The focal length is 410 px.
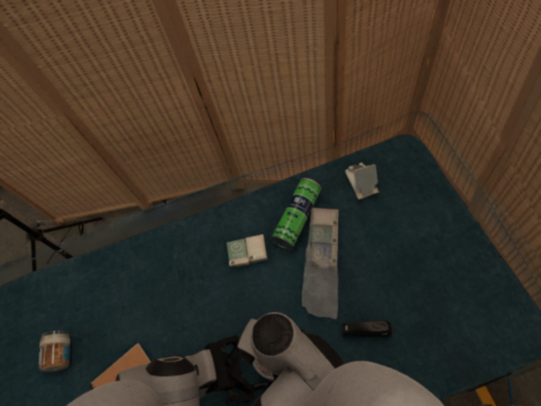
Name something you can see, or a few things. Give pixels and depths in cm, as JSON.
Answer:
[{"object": "clear plastic pack", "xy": [319, 230], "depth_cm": 112.2}, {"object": "black stapler", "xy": [354, 328], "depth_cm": 98.5}, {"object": "green chips can", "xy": [294, 220], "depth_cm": 112.0}, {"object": "clear jar", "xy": [57, 357], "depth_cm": 101.9}]

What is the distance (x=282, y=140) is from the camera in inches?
69.38

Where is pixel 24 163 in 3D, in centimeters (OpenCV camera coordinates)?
(-103.6, -16.5, 171.2)

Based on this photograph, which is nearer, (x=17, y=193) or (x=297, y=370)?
(x=297, y=370)

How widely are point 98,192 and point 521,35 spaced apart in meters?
1.813

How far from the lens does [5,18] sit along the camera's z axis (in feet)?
3.777

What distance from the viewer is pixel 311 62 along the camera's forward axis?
136.3 centimetres

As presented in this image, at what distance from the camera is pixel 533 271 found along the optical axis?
5.133 feet

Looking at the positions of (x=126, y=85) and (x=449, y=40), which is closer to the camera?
(x=126, y=85)

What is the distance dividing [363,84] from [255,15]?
0.537m

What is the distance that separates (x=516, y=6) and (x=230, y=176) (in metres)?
1.331

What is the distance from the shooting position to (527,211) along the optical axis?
1.485 metres

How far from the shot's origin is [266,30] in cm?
126.0

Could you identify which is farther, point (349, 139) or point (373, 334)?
point (349, 139)

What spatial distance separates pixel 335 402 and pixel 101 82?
133.6cm

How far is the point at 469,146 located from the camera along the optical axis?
1693 mm

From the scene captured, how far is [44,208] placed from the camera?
2.036m

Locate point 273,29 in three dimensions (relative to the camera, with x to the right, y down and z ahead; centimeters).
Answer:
(0.9, -53.6, 125.6)
